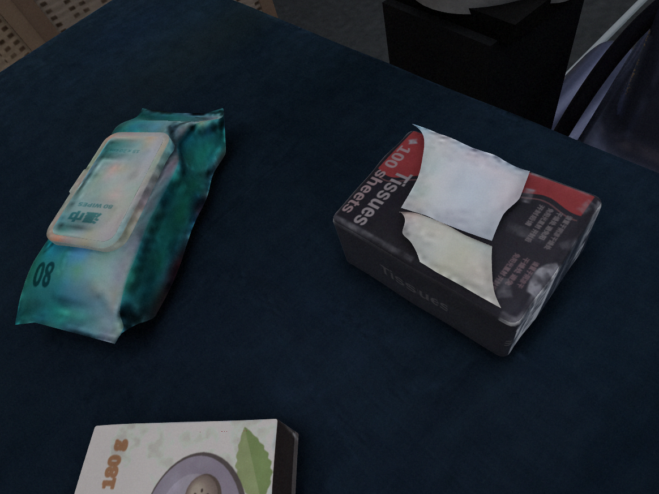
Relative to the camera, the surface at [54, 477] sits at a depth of 265mm.
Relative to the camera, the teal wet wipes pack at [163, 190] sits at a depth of 314mm.
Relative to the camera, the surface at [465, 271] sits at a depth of 215mm.
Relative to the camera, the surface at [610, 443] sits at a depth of 216mm.
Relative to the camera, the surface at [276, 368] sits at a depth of 272mm.
